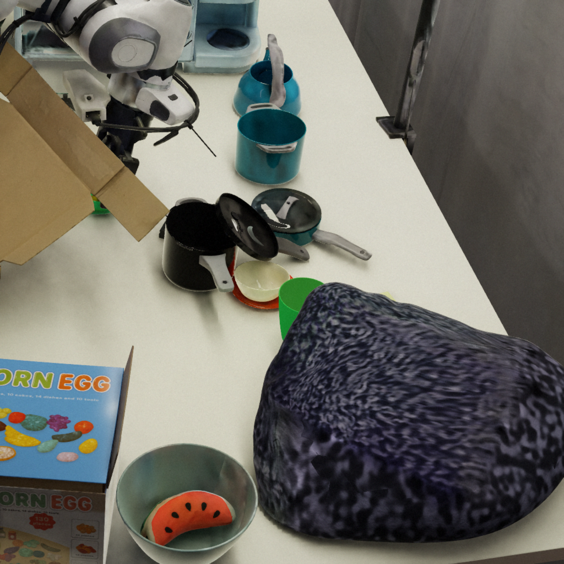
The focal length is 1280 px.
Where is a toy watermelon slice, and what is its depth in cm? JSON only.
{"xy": [203, 506], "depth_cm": 151.6}
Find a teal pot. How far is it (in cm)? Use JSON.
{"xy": [264, 158], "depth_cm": 208.0}
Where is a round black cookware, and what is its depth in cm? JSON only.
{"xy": [281, 215], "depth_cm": 199.3}
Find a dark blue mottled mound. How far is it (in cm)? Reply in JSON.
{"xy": [358, 367], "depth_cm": 157.5}
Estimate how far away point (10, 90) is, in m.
1.870
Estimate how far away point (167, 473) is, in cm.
156.0
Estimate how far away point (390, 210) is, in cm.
210.4
